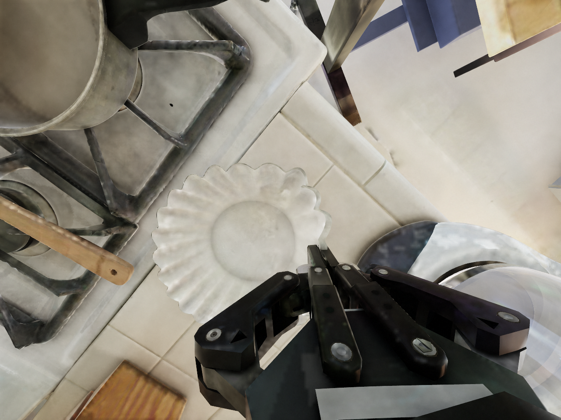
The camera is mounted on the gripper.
I'd like to know the distance between the burner grate near (102, 185) and the surface at (161, 36). A rough figure will do. 17 cm
Please tell me the depth of the burner grate near (102, 185) as seen from the camera. A rough figure will do. 22 cm
is the camera less than 20 cm away from the wooden utensil near (115, 272)
True or false? false
If I'm looking through this camera, how far away is the surface at (201, 353)? A rough figure will do. 8 cm
Quick one: depth of the surface at (161, 36)? A rough figure will do. 24 cm
what depth is the surface at (463, 210) at
A rough figure will do. 120 cm
Is the surface at (130, 128) more remote from the camera than the surface at (19, 113)? True or false? true
